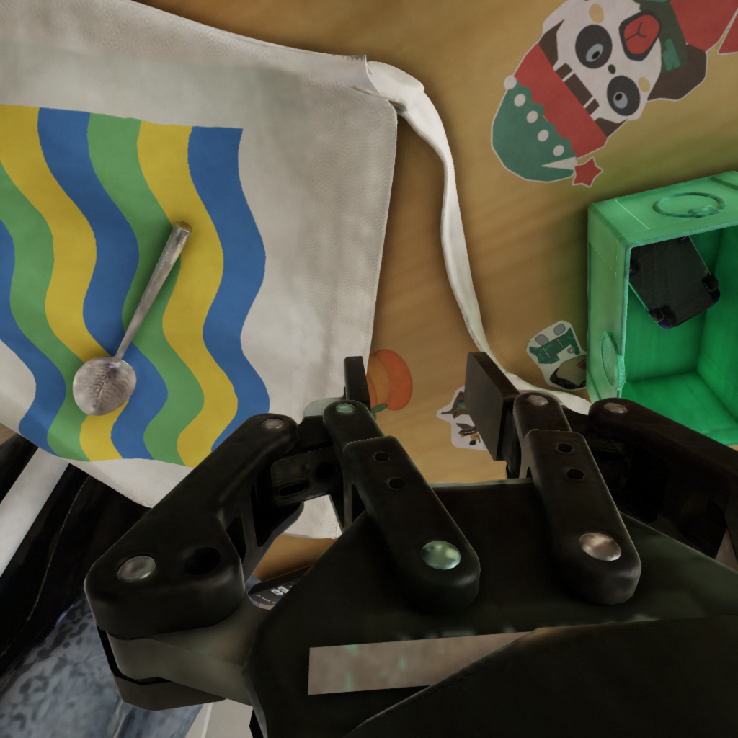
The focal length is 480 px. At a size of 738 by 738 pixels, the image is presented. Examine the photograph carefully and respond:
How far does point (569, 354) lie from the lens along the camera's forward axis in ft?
0.994

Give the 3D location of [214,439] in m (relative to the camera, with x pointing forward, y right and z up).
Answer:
(0.351, -0.112, -0.051)

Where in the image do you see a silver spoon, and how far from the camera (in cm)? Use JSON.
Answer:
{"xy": [93, 384], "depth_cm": 31.4}

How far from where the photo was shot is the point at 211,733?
1.414 meters

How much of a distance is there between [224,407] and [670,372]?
0.960ft

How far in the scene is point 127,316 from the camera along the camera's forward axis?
0.282 meters

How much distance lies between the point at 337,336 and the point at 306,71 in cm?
13.5

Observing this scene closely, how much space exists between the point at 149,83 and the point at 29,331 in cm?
17.1

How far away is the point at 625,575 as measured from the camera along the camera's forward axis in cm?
7.0

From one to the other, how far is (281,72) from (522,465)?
186 mm

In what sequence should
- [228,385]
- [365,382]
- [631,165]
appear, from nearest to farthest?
[365,382] < [631,165] < [228,385]

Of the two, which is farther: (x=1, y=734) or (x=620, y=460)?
(x=1, y=734)

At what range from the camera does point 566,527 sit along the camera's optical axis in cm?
7.8

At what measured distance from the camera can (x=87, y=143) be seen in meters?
0.221

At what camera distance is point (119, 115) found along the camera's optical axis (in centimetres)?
21.5

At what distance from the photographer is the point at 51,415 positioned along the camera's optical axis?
342 mm

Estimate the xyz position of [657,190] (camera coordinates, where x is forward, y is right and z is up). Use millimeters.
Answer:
(235, 140, 87)

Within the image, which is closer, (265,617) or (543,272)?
(265,617)
